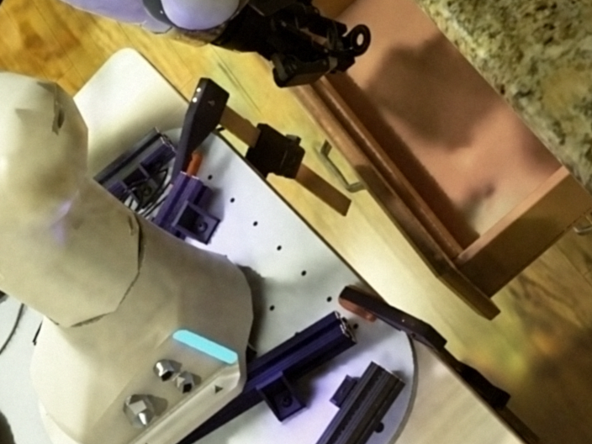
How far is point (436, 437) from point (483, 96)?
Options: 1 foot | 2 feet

2 feet

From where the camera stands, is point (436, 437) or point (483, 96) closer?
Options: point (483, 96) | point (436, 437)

point (436, 437)

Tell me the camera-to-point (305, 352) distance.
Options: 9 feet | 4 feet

4 feet

